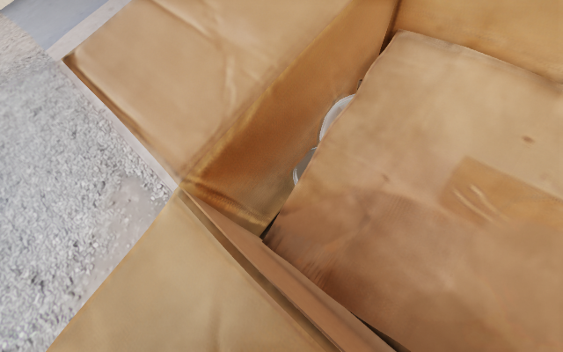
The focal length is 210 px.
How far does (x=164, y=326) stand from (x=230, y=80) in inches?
5.25

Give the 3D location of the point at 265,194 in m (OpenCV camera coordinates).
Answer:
(-0.018, 0.020, 0.228)

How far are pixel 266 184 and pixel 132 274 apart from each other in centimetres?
13.5

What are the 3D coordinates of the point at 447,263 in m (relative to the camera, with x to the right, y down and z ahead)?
(0.113, 0.059, 0.142)

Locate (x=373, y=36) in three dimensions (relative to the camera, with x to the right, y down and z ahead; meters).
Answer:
(0.091, -0.138, 0.207)

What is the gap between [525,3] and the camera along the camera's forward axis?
0.150m

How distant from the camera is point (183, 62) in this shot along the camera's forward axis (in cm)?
13.8

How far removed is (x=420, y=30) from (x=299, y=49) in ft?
0.509

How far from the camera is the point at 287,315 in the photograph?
83 mm

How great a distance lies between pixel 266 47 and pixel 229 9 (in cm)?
4.6

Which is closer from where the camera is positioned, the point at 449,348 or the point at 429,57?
the point at 449,348

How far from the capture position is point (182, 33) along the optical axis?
14.5cm

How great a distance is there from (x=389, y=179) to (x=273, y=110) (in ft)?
0.356

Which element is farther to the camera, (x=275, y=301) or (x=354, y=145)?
(x=354, y=145)

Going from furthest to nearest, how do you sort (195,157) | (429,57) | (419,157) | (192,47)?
(429,57), (419,157), (192,47), (195,157)

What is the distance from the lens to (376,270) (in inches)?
5.95

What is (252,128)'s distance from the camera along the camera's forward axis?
0.463 ft

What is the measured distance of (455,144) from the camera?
6.67 inches

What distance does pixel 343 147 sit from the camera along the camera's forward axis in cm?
19.1

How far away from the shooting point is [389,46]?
0.212 metres

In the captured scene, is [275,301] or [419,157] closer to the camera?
[275,301]

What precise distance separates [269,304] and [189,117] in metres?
0.109

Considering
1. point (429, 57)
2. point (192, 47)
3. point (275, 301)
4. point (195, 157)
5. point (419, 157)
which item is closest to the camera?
point (275, 301)
